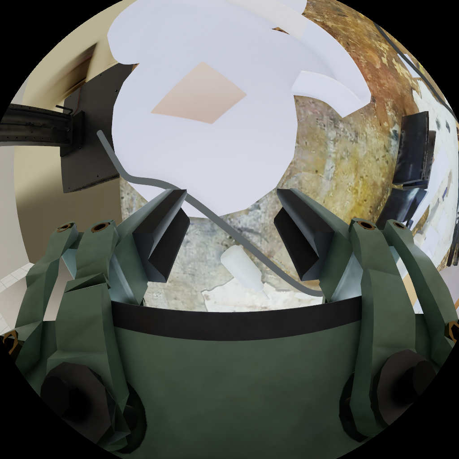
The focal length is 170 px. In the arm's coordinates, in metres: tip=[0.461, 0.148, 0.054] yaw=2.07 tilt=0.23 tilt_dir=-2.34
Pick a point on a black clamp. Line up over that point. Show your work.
Black clamp: at (405, 173)
Spot straight below the gripper: (235, 193)
Offset right in the image ≈ 0.220 m
Offset up in the image ≈ 0.045 m
Image right, in the arm's axes = (cos(yaw), sin(yaw)) = (cos(2.07), sin(2.07)) = (-0.479, 0.878)
Image up, in the arm's axes = (-sin(yaw), cos(yaw)) = (-0.878, -0.479)
Move = offset right · image right + offset up · image up = 0.220 · (-0.479, 0.878) + 0.045 · (-0.878, -0.479) = (-0.145, 0.172) m
Goal = tip + move = (0.461, 0.148) + (-0.145, 0.172) = (0.316, 0.320) m
Length of the move = √((-0.145)² + 0.172²) = 0.225 m
Lined up already (within 0.02 m)? 0.225 ≥ 0.02, so no
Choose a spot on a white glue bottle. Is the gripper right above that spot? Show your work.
White glue bottle: at (234, 260)
Spot straight below the gripper: (235, 193)
Offset right in the image ≈ 0.000 m
Offset up in the image ≈ -0.065 m
Image right, in the arm's axes = (cos(yaw), sin(yaw)) = (cos(2.07), sin(2.07)) = (-0.479, 0.878)
Image up, in the arm's axes = (-sin(yaw), cos(yaw)) = (-0.878, -0.479)
Move = offset right · image right + offset up · image up = 0.000 · (-0.479, 0.878) + (-0.065) · (-0.878, -0.479) = (0.057, 0.031) m
Goal = tip + move = (0.461, 0.148) + (0.057, 0.031) = (0.518, 0.179) m
Length of the move = √(0.057² + 0.031²) = 0.065 m
Lined up (within 0.02 m)? 0.065 ≥ 0.02, so no
